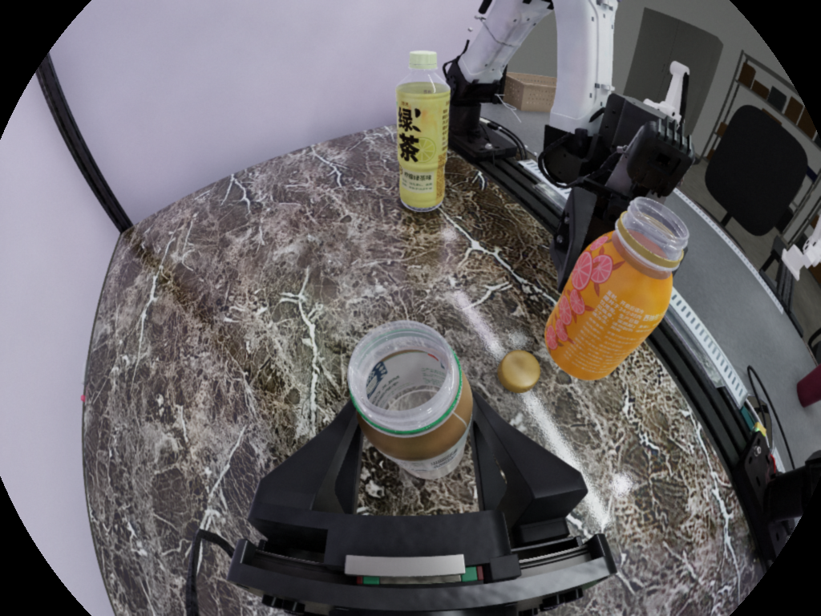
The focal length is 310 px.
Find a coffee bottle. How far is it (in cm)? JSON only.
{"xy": [436, 403], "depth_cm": 9.1}
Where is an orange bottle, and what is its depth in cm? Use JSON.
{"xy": [641, 245], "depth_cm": 11.1}
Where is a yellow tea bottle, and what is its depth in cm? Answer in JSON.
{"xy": [427, 164], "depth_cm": 33.9}
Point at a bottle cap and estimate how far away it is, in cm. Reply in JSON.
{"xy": [518, 369], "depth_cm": 26.2}
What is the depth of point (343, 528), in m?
0.06
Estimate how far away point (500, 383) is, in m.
0.27
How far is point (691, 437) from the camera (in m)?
0.21
